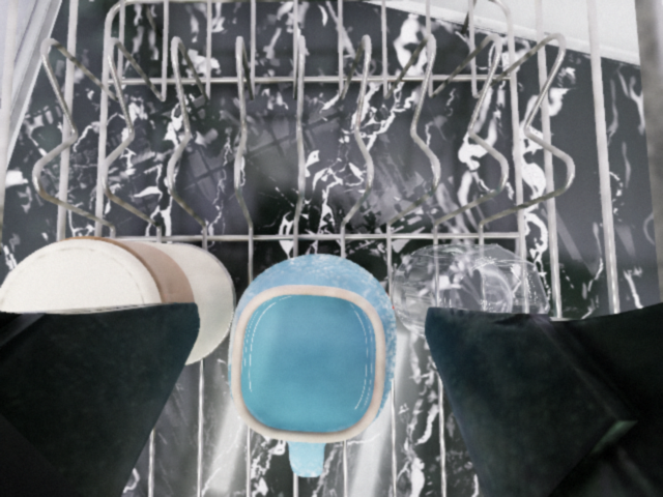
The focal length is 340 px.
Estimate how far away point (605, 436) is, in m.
0.046
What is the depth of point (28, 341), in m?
0.055
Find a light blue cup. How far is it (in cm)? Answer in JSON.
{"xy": [314, 367], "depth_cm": 11.1}
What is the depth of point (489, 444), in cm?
7.8
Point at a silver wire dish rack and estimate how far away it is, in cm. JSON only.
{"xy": [300, 57], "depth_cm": 15.5}
